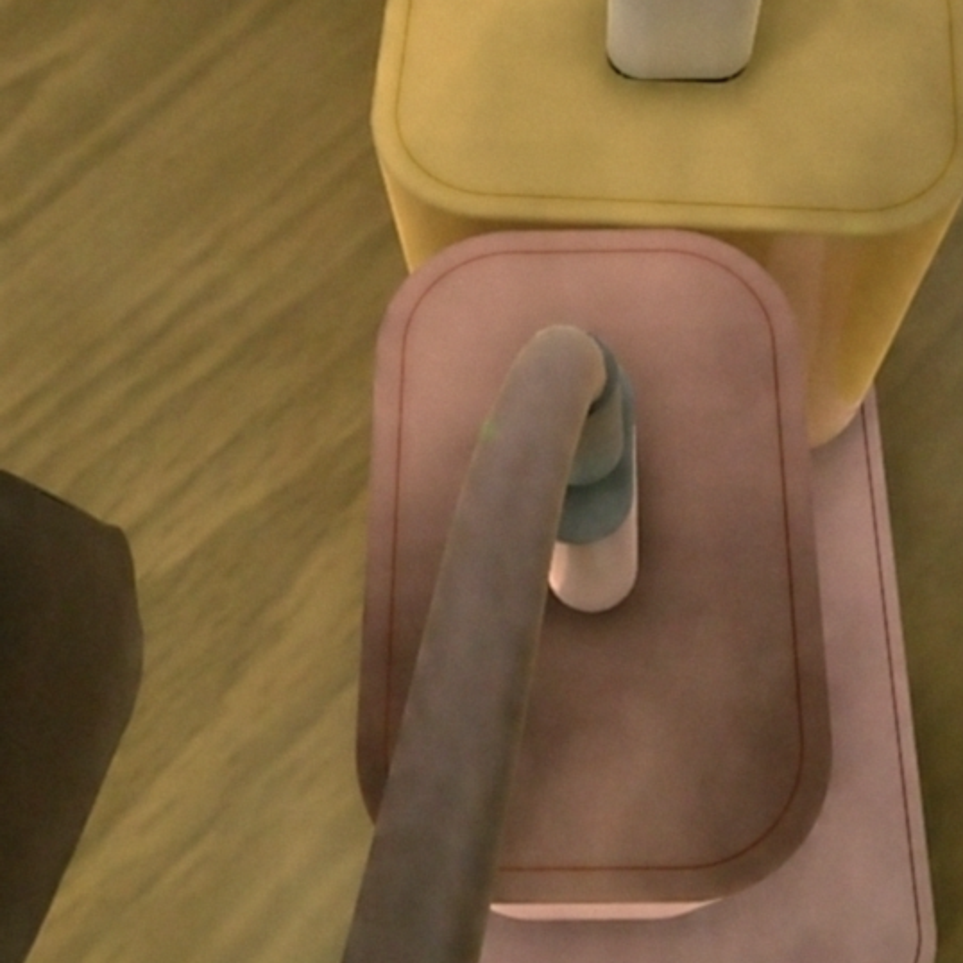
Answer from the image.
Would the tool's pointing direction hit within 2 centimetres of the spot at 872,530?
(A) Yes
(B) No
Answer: (B) No
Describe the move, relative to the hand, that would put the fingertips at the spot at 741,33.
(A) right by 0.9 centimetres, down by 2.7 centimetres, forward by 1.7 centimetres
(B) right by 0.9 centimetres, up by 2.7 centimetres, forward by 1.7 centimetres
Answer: (B) right by 0.9 centimetres, up by 2.7 centimetres, forward by 1.7 centimetres
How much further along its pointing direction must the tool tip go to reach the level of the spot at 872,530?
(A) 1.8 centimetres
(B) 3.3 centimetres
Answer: (B) 3.3 centimetres
